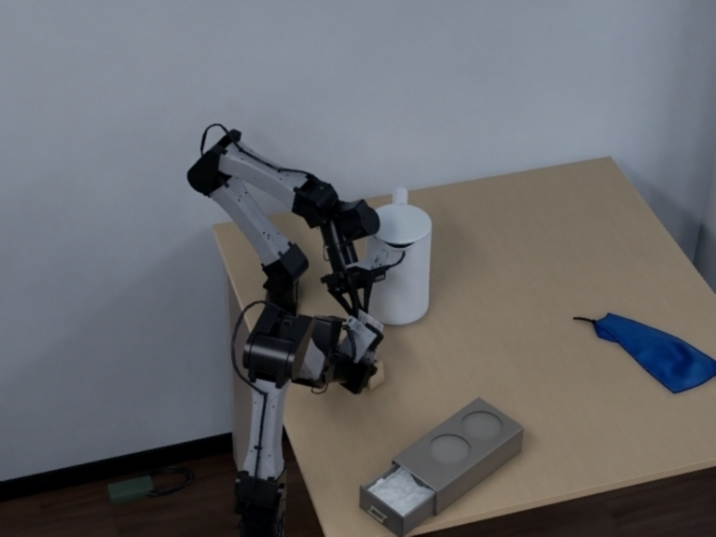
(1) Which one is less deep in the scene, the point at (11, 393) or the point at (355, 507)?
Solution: That's the point at (355, 507).
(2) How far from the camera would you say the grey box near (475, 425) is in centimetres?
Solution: Maybe 295 cm.
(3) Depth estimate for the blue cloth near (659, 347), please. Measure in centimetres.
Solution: Depth: 323 cm.
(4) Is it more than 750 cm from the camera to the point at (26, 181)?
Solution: no
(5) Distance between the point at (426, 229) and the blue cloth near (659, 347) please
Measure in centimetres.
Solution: About 55 cm, straight-line.
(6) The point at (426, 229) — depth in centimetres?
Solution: Somewhere near 318 cm.
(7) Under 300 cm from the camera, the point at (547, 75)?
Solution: no
